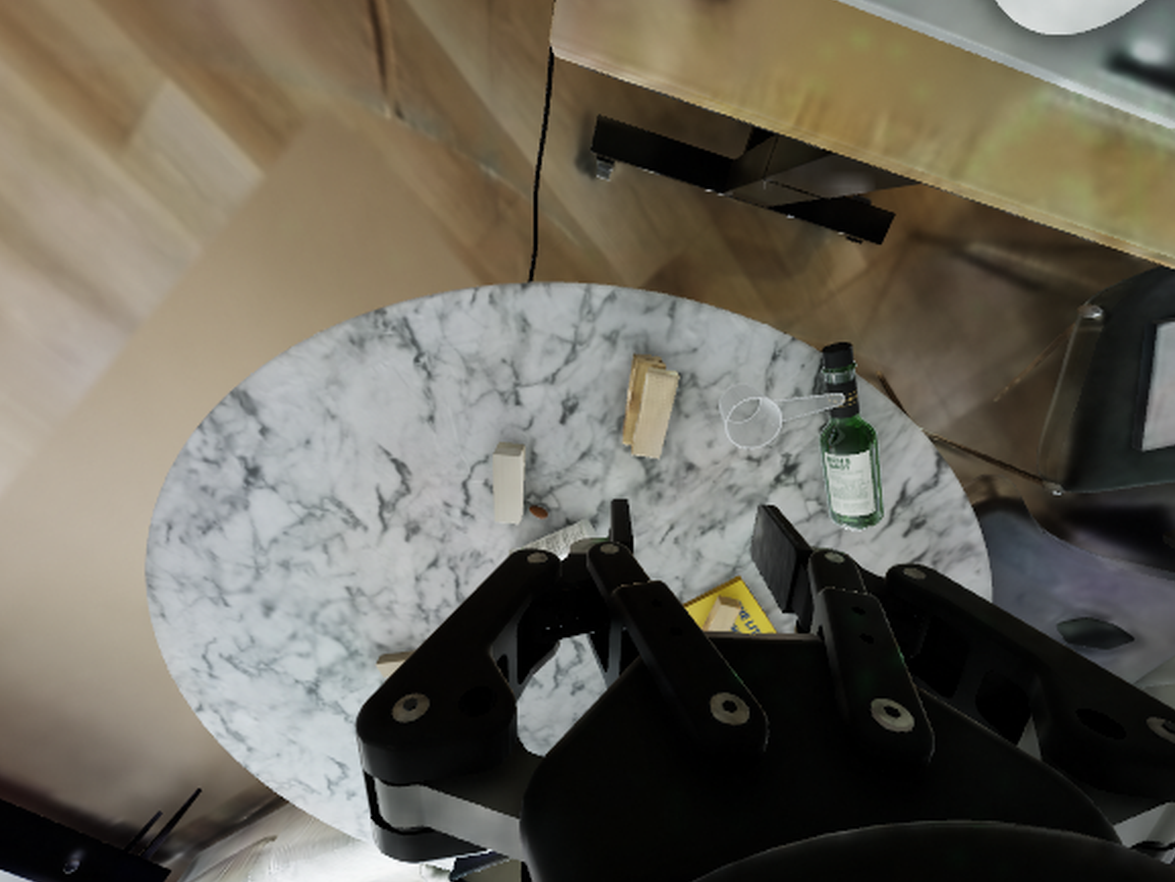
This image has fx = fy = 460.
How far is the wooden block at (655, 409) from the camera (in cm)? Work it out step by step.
Physical span ≈ 7.7 cm
Opposite edges: (645, 456), (664, 368)
Span in pixels = √((664 - 645)² + (456 - 368)²) = 90 px
Depth = focal length × physical span / span in pixels = 460 × 7.7 / 90 = 39.4 cm
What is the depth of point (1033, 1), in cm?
27.2
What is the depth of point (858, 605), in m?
0.096
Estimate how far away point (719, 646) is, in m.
0.091
